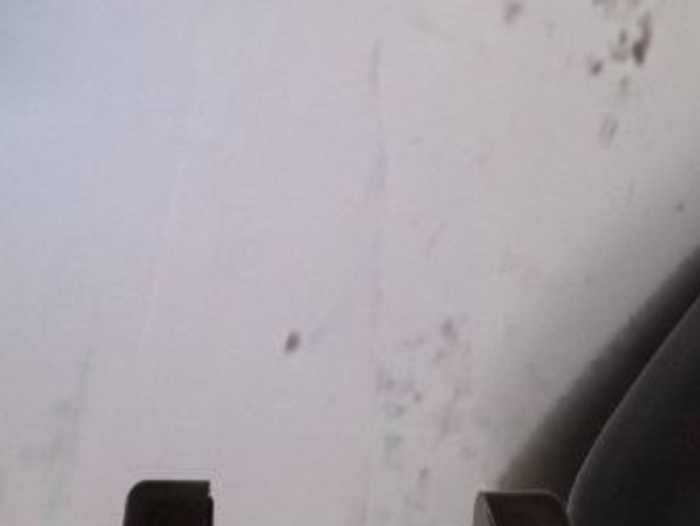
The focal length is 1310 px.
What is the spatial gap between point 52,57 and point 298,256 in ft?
0.177

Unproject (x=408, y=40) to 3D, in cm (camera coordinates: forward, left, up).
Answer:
(23.1, -1.0, 3.9)

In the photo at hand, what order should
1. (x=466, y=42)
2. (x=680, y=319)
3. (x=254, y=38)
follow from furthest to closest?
(x=680, y=319) > (x=466, y=42) > (x=254, y=38)

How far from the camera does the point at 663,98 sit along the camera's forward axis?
10.26 inches

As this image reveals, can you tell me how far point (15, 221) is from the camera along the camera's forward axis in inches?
7.82

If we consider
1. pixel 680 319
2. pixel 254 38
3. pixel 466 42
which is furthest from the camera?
pixel 680 319

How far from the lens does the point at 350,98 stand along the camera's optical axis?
226 millimetres

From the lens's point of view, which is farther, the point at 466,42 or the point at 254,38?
the point at 466,42

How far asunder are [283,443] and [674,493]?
0.065m

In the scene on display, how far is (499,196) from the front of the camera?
243mm

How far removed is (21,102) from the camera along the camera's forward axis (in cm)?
19.7

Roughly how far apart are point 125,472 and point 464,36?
9.7 centimetres

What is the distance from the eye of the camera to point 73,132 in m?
0.202

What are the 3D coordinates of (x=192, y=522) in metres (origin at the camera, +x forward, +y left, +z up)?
(0.108, 0.013, -0.021)

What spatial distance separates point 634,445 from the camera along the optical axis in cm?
23.6

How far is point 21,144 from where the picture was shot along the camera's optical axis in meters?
0.198

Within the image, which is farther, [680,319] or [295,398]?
[680,319]

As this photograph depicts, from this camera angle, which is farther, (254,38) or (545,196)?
(545,196)

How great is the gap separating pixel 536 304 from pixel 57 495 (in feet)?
0.317

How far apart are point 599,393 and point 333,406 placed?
0.192 ft

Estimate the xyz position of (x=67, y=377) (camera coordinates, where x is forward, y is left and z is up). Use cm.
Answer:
(20.5, 4.5, -1.8)

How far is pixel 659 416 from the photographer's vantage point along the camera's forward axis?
0.779ft

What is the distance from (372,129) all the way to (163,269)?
0.045 meters
